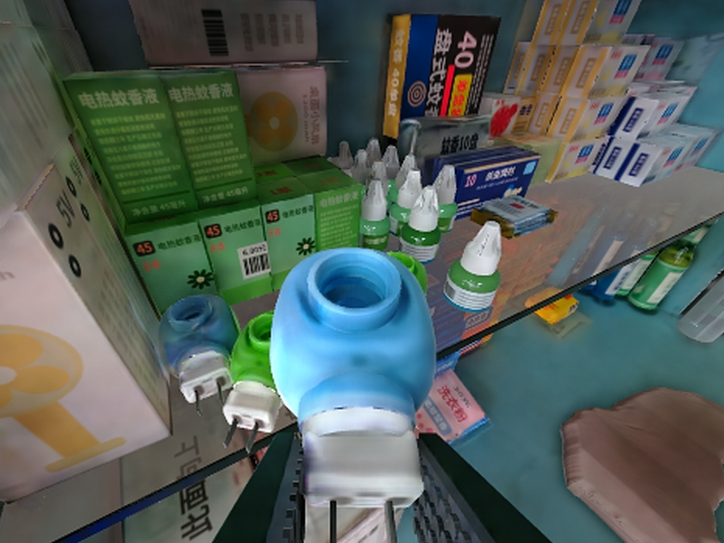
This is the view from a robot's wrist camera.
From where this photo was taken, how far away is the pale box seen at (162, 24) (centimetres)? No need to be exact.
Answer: 21cm
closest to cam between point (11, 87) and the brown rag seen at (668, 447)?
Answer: point (11, 87)
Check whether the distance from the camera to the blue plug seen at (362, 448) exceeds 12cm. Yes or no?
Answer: no
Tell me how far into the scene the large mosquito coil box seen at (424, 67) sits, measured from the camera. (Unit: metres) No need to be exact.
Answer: 0.39m
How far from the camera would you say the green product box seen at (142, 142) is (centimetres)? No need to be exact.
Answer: 17cm
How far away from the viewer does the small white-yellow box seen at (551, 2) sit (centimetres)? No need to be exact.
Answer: 46cm
